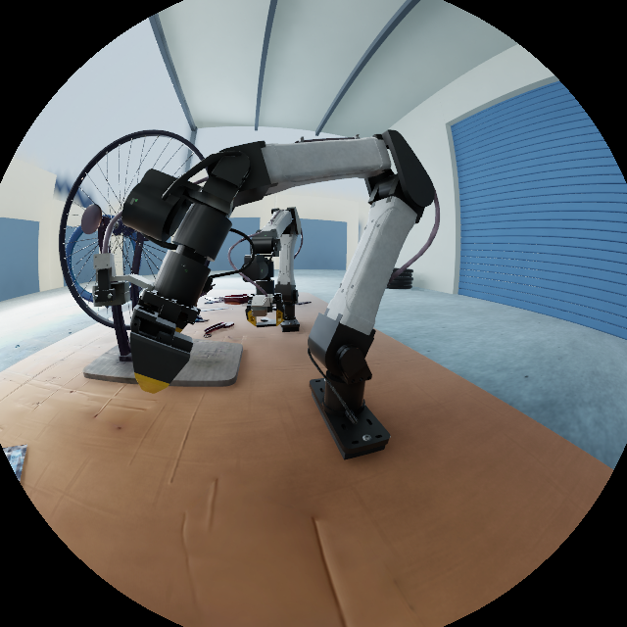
Judging by eye, the spot at pixel 140,443 is 24.9 centimeters from the camera.
Measured in 3D, the distance from the spot at pixel 398,273 to the spot at pixel 332,546 is 35.3 centimeters.
The z-distance from the camera to the spot at pixel 244,322 is 98.0 centimeters.
From the viewpoint, the spot at pixel 398,273 is farther than the spot at pixel 332,546 by approximately 18.1 centimeters.
From where the picture was taken, the spot at pixel 99,210 is about 31.5 centimeters away.
From the viewpoint of this photo, the spot at pixel 92,217 is 31.3 centimeters away.
From the lens, the spot at pixel 412,400 is about 41.2 centimeters away.
A straight line from the spot at pixel 412,400 to the spot at pixel 99,210 would be 77.0 centimeters long.
